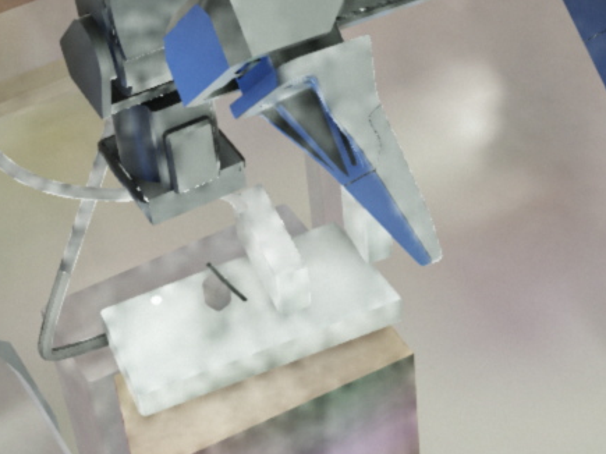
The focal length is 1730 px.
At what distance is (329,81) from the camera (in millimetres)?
510

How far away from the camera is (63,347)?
1.267 m

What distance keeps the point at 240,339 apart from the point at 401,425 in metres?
0.147

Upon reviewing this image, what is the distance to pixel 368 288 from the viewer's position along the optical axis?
4.165 feet

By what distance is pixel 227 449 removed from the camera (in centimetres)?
121.5

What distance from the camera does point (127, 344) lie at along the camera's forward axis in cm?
124.7

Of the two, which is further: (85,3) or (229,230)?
(229,230)

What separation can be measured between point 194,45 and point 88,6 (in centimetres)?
37.3

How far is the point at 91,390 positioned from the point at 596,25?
2.469ft

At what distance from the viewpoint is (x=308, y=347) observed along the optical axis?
4.105 ft

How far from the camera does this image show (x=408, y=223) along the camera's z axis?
0.528 m

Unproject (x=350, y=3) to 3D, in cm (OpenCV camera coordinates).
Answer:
(1.5, -6.9, 53.6)

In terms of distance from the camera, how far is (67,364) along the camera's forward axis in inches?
51.38

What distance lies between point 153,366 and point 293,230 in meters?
0.190

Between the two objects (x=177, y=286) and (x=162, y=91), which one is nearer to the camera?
(x=162, y=91)

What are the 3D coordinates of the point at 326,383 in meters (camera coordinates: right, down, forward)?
(0.017, 0.112, 1.237)

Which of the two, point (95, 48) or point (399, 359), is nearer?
point (95, 48)
